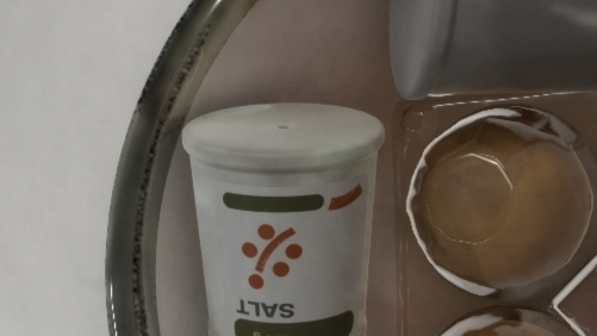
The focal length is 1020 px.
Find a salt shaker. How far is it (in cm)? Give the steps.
Location: (306, 223)
Opposite edges: (202, 260), (369, 260)
Apparent size = 369 - 202 = 167 px
True size ≈ 3.7 cm
Distance = focal length × true size / apparent size = 1020 × 3.7 / 167 = 22.6 cm
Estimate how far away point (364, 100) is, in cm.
27.4
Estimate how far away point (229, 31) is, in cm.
23.3
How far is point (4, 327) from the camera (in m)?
0.33
